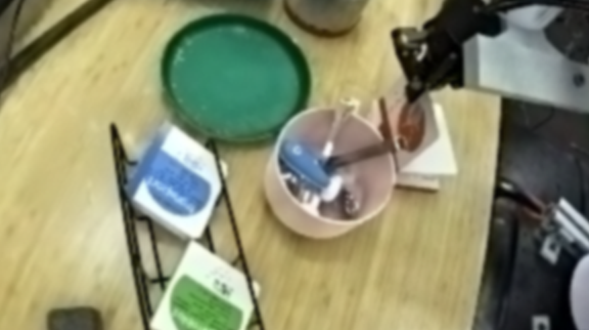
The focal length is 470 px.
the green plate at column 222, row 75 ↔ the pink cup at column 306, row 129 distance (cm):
13.5
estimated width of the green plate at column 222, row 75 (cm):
18.7
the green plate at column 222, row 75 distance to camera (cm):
56.4
